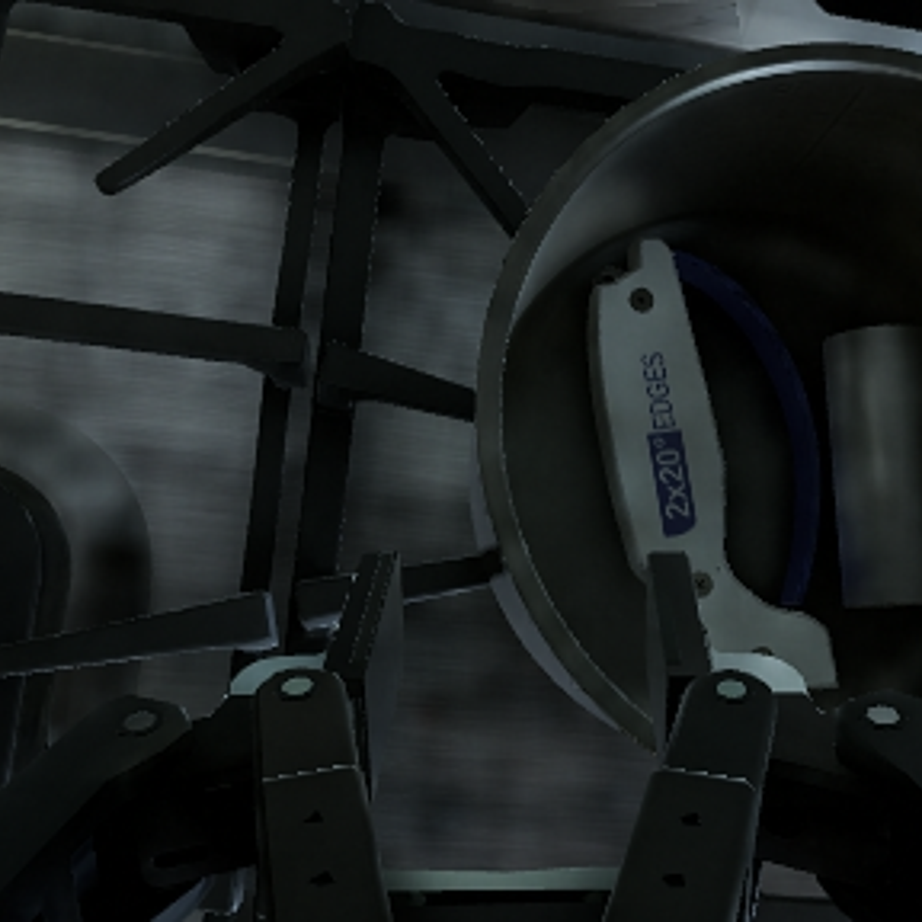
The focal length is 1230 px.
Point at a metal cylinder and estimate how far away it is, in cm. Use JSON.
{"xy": [907, 465], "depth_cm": 34.0}
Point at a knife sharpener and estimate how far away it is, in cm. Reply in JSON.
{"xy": [625, 324], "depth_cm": 35.0}
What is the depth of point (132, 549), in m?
0.41
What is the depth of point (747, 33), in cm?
38.7
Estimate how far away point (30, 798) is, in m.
0.14
